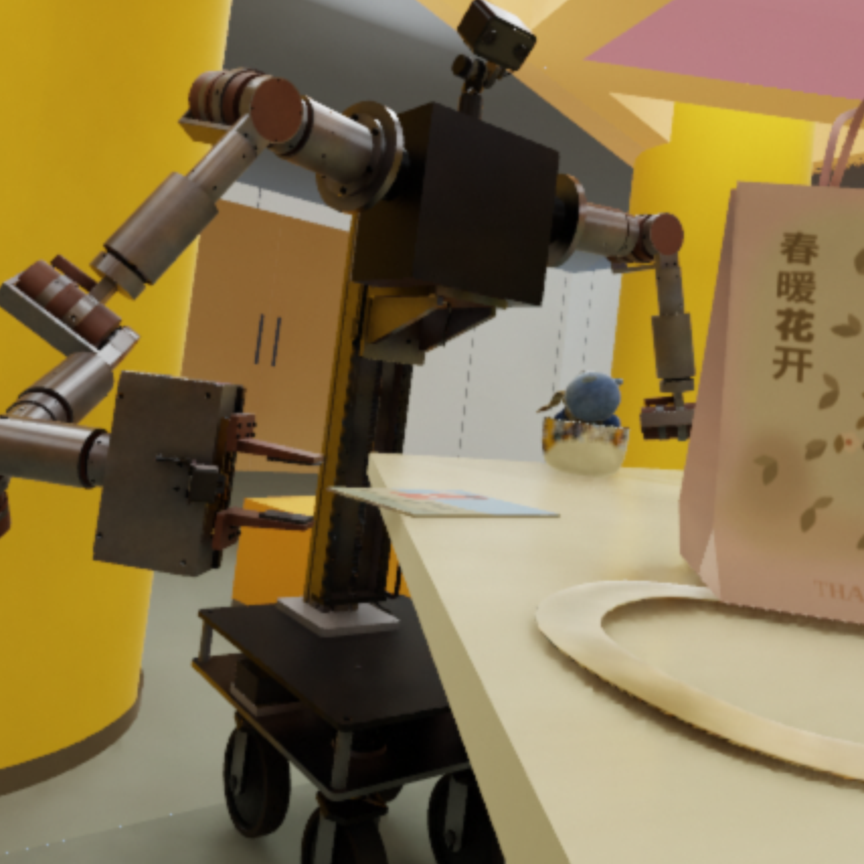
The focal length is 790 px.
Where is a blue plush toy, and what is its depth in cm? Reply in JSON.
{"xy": [601, 389], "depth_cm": 95.9}
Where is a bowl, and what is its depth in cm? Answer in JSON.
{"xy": [583, 458], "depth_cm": 96.7}
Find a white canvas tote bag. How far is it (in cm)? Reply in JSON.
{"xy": [587, 642], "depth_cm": 27.3}
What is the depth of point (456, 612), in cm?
30.9
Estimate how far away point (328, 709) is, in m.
1.095
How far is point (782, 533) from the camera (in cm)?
36.9
